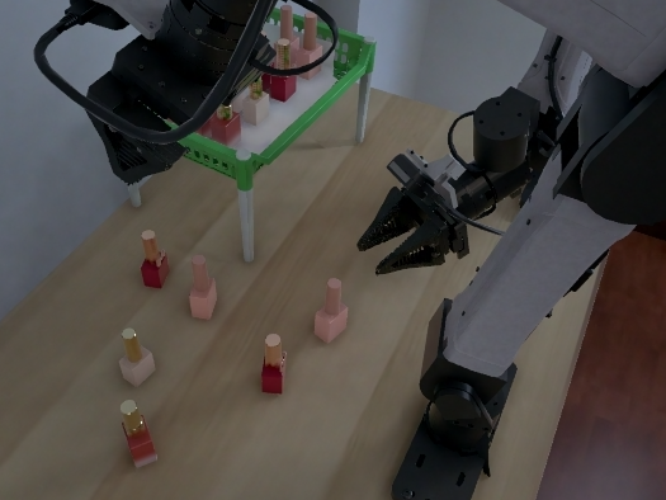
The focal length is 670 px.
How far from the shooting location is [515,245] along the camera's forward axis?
474mm

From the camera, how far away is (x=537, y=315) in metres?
0.507

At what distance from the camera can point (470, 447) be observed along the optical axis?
64.7 cm

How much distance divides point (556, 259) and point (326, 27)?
22.66 inches

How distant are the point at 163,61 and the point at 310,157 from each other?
56.9cm

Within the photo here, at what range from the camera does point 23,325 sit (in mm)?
752

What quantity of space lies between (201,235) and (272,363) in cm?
25.3

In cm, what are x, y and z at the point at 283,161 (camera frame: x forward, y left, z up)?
(97.8, 7.2, 12.8)

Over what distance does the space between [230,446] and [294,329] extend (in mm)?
160

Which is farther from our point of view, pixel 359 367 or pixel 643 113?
pixel 359 367

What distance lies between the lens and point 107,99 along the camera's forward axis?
41.0 centimetres

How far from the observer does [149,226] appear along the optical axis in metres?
0.872

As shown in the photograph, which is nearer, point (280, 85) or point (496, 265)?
point (496, 265)

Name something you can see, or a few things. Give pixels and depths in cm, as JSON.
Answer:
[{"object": "pink bottle", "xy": [327, 333], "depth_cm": 74.4}, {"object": "dark red bottle", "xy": [277, 378], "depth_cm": 68.8}, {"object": "green rack", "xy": [358, 61], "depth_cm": 89.6}]

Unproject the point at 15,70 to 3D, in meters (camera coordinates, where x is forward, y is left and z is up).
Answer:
(0.654, 0.312, 0.176)

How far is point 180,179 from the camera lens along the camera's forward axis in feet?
3.081

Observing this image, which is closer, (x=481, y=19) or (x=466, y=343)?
(x=466, y=343)

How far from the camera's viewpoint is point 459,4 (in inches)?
71.37
